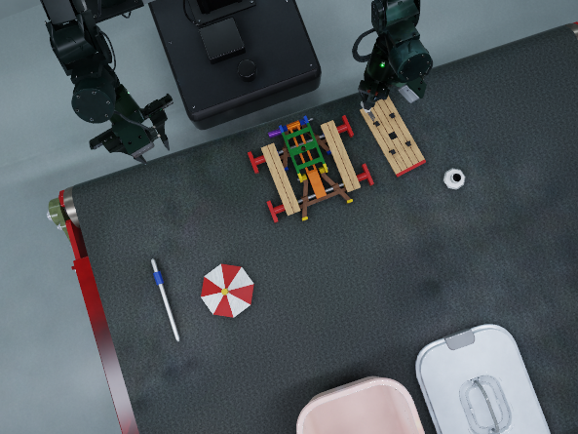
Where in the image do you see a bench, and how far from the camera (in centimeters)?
[326,127], 108.4 centimeters

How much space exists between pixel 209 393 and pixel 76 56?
28.46 inches

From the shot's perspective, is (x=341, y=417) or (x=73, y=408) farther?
(x=73, y=408)

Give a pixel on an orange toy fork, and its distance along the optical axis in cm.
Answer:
[315,179], 107.3 cm

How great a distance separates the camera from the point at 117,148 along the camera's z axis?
880mm

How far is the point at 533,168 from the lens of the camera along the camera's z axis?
1.088 metres

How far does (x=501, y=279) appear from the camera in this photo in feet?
3.507

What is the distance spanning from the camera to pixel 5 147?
1.934 m

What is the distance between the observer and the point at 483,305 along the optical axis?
3.494ft

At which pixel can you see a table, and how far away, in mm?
[384, 110], 1103 mm

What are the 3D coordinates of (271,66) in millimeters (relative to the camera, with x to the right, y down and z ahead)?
(-61, -519, 1669)

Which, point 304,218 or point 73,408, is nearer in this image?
point 304,218

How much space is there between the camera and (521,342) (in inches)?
41.62

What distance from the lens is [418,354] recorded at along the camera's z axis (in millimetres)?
1051

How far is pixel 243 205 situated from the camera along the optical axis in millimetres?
1094

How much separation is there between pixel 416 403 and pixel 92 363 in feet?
4.325

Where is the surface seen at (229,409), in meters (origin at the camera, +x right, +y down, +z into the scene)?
(-0.129, 0.417, 1.057)

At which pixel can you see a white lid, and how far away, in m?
(469, 391), 1.031 m

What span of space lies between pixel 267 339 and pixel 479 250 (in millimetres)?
508

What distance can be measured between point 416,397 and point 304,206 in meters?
0.480

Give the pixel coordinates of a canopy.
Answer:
(224,284)

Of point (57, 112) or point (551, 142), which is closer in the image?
point (551, 142)
